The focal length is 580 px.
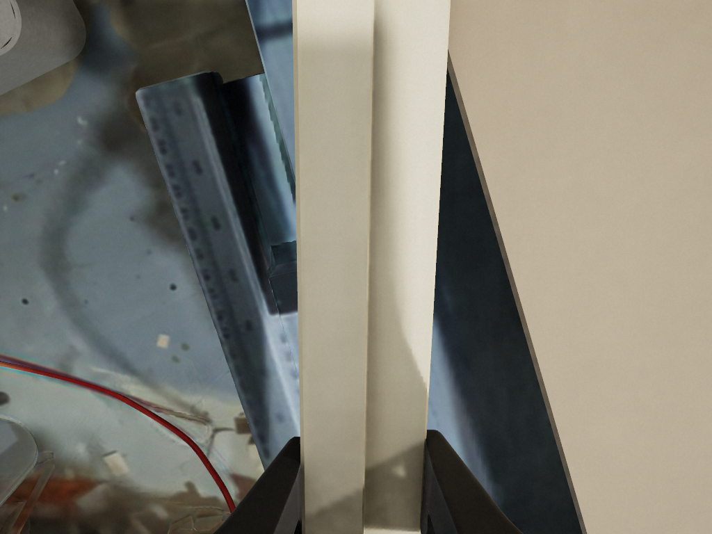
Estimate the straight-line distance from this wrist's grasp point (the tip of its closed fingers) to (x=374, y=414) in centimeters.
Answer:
1.6

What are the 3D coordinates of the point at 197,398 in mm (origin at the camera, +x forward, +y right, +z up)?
(1205, -330, -275)

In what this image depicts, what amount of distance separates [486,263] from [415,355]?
0.501 ft

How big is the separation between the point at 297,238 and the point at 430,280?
2.3 cm

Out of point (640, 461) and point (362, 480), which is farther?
point (640, 461)

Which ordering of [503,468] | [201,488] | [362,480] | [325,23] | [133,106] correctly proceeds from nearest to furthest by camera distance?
[325,23] < [362,480] < [503,468] < [133,106] < [201,488]

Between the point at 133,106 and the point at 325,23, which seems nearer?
the point at 325,23

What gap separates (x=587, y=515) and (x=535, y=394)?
0.10 metres

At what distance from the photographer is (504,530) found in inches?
2.86

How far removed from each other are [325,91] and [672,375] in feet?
0.40

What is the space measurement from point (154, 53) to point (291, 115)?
2.958 feet

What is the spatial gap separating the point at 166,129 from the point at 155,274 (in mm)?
946

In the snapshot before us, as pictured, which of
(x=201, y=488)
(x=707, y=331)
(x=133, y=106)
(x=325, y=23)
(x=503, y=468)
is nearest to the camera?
(x=325, y=23)

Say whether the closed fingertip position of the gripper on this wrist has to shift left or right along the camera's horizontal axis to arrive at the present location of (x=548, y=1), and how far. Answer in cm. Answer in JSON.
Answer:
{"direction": "right", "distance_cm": 4.0}

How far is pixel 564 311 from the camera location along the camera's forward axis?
14.4 cm

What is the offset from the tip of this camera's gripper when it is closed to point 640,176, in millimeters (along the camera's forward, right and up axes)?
(22, 65, 58)

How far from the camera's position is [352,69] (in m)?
0.08

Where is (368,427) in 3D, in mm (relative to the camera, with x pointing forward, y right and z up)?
(102, 2, -28)

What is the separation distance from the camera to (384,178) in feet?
0.29

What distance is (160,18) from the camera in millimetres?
990

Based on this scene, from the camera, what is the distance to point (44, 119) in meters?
1.04

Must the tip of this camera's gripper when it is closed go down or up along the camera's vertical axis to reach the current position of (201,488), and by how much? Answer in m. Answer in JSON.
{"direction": "down", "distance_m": 0.449}

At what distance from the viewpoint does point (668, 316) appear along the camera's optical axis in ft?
0.47

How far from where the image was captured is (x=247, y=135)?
24.8cm

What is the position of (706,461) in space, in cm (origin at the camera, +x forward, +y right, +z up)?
(15.7, 9.5, -5.3)

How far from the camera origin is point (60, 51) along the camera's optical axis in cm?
88.6
